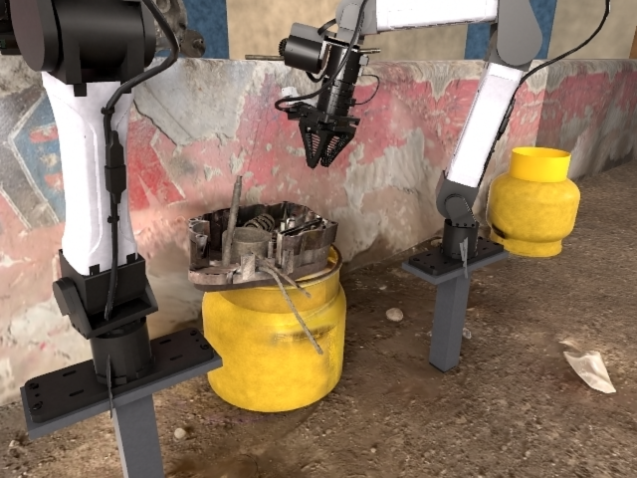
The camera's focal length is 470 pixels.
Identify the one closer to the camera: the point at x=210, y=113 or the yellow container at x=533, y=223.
point at x=210, y=113
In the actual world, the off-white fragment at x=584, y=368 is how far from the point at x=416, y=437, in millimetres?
391
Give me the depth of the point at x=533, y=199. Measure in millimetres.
1412
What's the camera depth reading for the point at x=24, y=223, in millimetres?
766
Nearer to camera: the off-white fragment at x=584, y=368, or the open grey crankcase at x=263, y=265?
open grey crankcase
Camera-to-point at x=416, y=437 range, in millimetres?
785
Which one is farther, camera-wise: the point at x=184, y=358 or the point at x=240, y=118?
point at x=240, y=118
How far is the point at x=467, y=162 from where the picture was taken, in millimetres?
785
